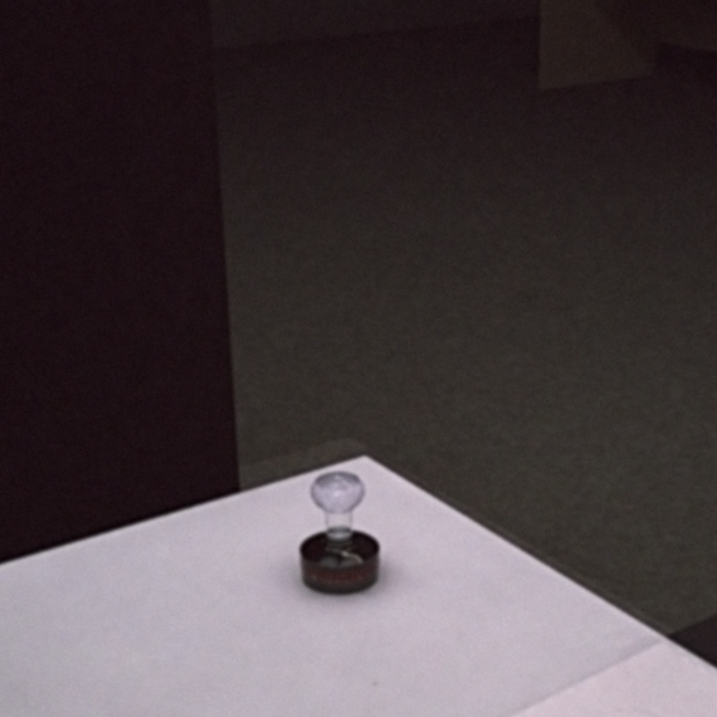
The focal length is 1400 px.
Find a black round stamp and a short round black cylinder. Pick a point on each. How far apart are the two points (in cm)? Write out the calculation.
Black round stamp: pixel (325, 556), depth ≈ 90.6 cm
Short round black cylinder: pixel (333, 586), depth ≈ 90.4 cm
Offset in the image plane ≈ 2.0 cm
Depth offset = 90.6 - 90.4 = 0.2 cm
Straight-line distance = √(offset in the image plane² + depth offset²) = √(2.0² + 0.2²) = 2.0 cm
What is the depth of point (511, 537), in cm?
226.6
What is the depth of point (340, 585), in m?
0.90
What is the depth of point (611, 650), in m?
0.85
